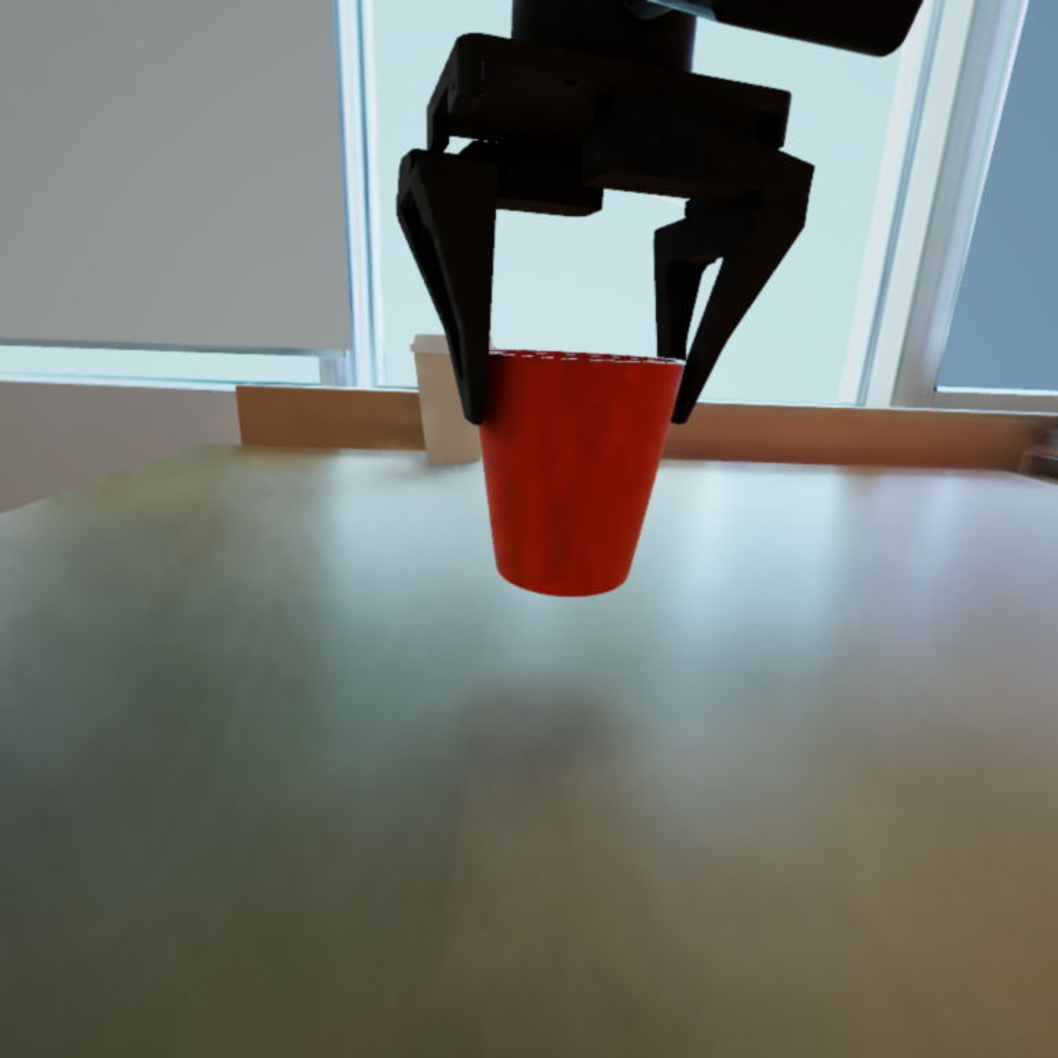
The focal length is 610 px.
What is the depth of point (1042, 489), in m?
0.628
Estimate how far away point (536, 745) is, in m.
0.206
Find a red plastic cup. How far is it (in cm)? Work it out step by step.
Position in the image: (568, 509)
Edges: (553, 596), (588, 352)
Span in the image = √((588 - 553)² + (596 - 352)²) = 246 px
Actual span ≈ 8.7 cm
Distance = focal length × actual span / span in the image = 610 × 8.7 / 246 = 21.6 cm
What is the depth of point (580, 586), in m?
0.223
